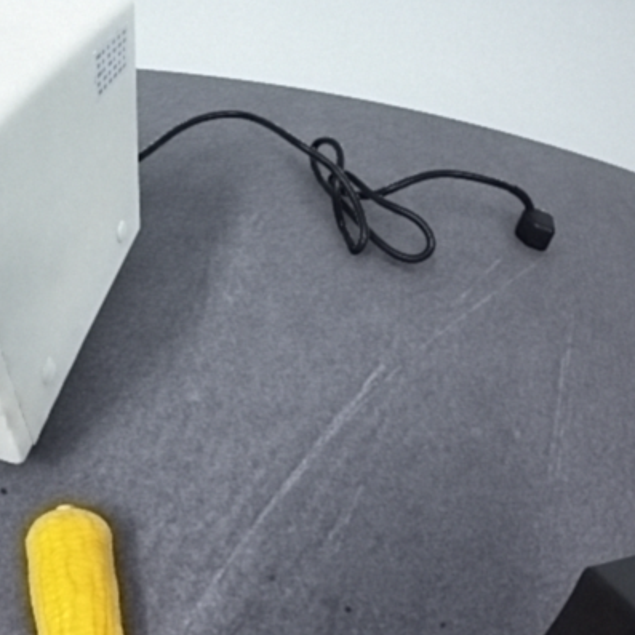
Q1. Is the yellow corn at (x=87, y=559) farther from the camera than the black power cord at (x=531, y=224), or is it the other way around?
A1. The black power cord

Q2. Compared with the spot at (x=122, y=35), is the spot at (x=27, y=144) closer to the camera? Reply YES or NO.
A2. YES

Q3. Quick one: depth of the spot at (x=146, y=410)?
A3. About 34.4 centimetres

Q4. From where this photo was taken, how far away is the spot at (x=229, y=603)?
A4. About 27.5 centimetres

